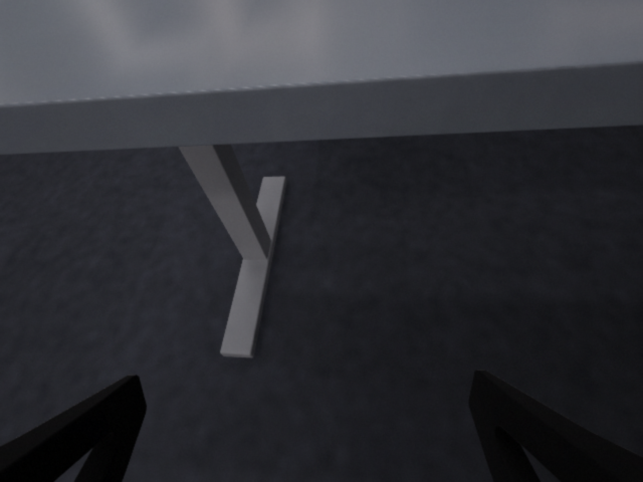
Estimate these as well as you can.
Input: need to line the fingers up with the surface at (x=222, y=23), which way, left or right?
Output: Left.
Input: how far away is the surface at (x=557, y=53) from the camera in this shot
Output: 11.2 cm.
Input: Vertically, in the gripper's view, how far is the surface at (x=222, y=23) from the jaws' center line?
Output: 11.4 cm up.
